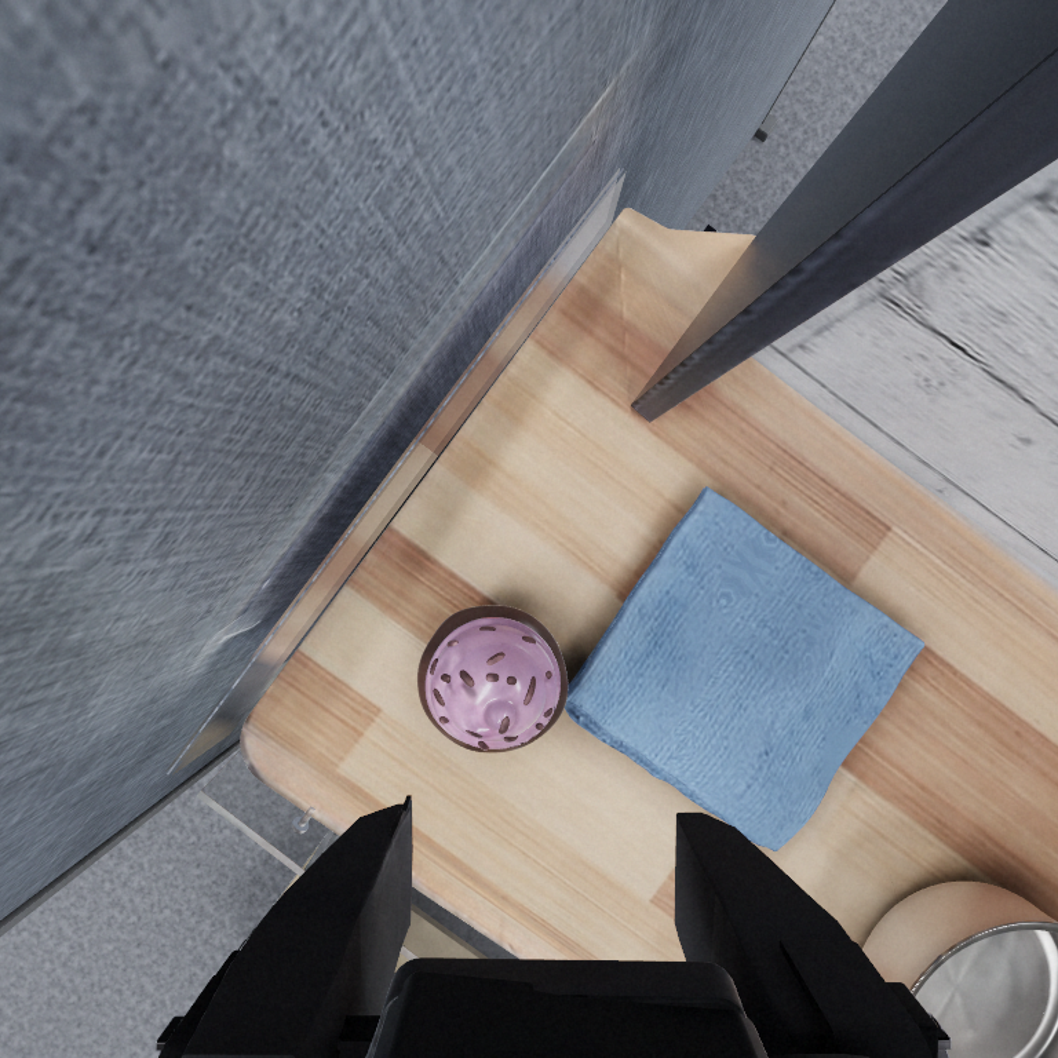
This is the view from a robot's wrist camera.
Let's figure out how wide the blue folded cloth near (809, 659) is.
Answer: roughly 10.7 centimeters
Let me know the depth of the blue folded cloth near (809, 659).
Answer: roughly 19.1 centimeters
